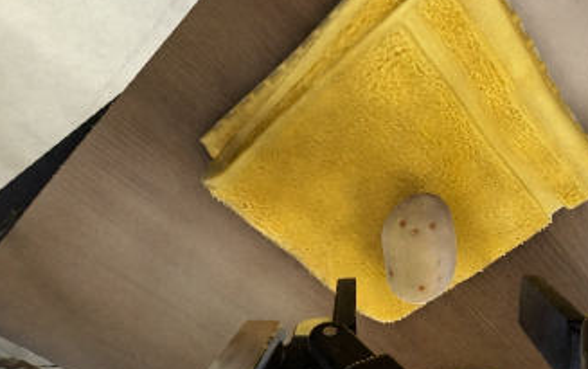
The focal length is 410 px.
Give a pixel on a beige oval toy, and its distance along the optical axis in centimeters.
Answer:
[423, 243], 18.8 centimeters

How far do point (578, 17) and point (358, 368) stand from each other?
0.205 metres

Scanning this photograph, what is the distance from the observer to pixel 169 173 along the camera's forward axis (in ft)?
0.855

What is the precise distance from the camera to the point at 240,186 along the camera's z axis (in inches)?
8.50

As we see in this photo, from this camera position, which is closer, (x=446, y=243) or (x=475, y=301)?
(x=446, y=243)

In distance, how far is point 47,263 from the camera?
30.4cm

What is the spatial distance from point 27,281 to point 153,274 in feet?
0.278

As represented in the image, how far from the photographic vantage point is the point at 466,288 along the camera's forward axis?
26.9 centimetres

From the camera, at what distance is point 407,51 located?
18.7cm

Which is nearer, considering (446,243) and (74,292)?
(446,243)

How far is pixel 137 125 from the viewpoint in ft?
0.818

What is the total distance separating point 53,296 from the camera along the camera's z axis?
1.042ft

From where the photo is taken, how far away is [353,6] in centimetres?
18.9

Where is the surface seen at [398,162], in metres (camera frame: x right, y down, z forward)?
(0.059, -0.011, 0.214)

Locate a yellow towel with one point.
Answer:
[396,67]

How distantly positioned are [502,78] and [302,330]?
0.495ft

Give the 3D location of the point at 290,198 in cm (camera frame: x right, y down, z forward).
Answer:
(0.2, 0.8, 23.0)

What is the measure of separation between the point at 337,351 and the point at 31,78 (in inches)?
44.24

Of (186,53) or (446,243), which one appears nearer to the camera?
(446,243)
